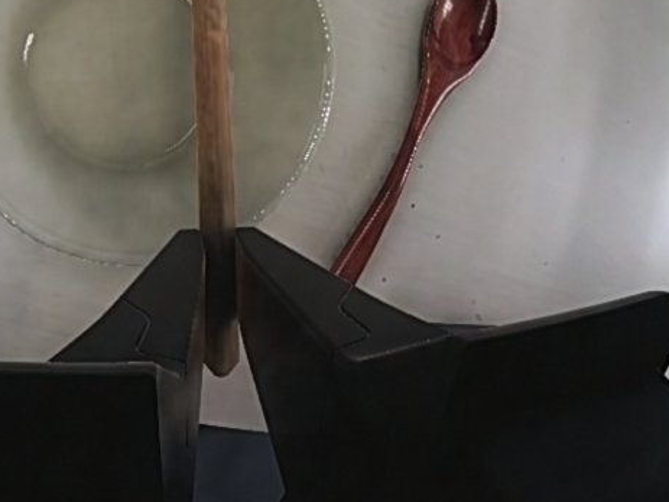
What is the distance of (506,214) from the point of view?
1.009 feet

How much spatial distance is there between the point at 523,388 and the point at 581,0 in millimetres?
341

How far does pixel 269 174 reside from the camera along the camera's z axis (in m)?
0.18

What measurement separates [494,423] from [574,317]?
0.41 inches

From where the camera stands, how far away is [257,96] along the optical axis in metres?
0.20

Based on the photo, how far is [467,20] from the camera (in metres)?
0.26

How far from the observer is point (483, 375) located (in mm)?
42

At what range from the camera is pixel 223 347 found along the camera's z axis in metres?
0.10

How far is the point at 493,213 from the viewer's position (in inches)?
11.91

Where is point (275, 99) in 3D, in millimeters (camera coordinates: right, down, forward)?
(-20, -53, 193)

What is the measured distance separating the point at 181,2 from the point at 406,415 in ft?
0.63

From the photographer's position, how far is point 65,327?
212mm

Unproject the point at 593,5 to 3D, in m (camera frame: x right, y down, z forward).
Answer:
(0.176, -0.143, 0.316)
